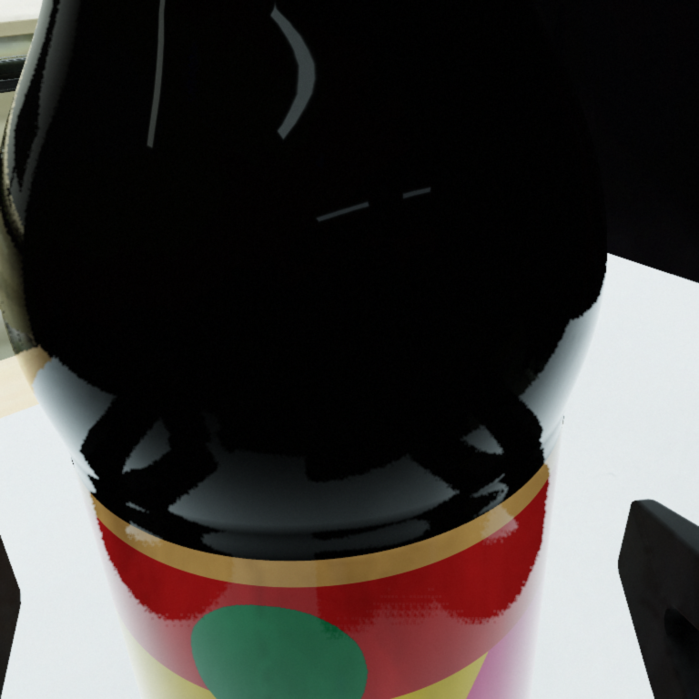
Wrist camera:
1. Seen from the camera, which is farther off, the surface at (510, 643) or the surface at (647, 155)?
surface at (647, 155)
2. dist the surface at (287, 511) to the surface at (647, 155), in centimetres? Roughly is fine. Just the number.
147
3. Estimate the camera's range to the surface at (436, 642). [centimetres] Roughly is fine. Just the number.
8
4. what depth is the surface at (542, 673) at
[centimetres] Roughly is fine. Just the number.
26
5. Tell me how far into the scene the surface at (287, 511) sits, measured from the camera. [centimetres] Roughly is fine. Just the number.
6
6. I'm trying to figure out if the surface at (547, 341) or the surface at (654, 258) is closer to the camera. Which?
surface at (547, 341)
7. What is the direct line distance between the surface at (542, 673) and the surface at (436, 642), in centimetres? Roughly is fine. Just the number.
21
